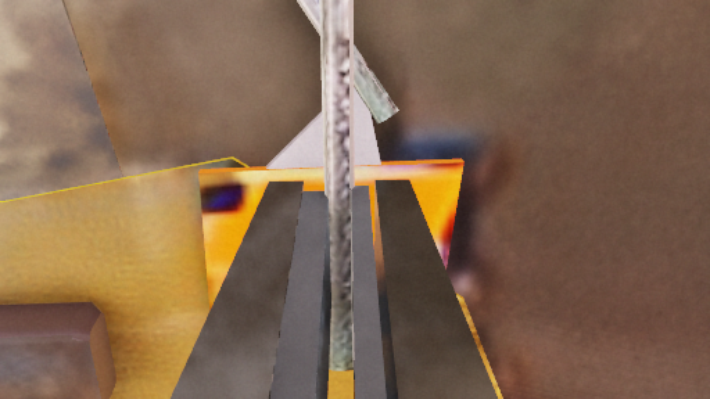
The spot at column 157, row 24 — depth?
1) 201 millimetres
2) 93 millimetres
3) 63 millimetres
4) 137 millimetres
2
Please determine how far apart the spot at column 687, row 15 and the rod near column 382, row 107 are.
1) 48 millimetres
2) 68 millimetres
1
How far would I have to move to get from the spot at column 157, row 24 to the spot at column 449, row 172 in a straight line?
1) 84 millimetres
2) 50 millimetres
2
